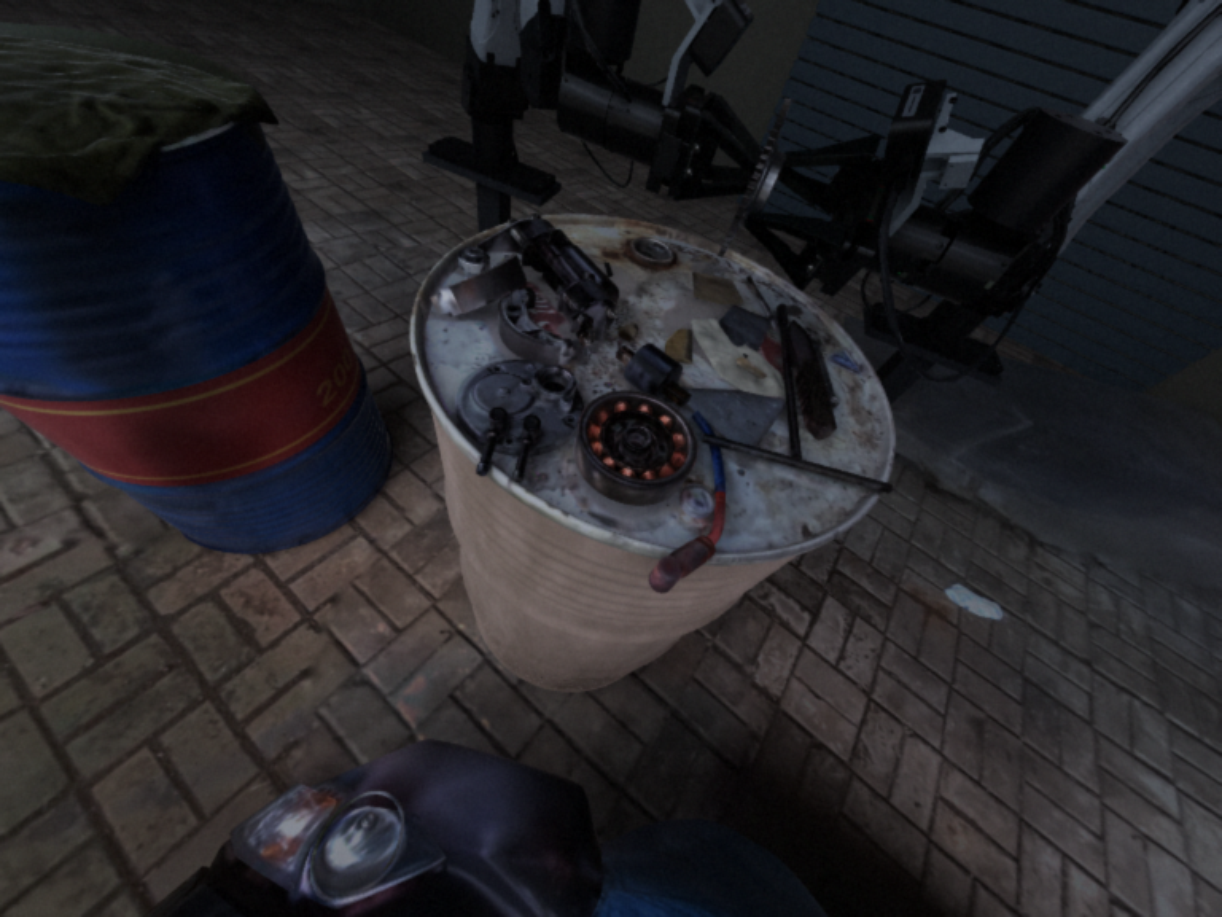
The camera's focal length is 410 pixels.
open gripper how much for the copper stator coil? Around 0.105 m.
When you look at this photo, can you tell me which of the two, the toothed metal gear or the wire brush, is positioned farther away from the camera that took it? The wire brush.
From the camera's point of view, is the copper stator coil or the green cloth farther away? The green cloth.
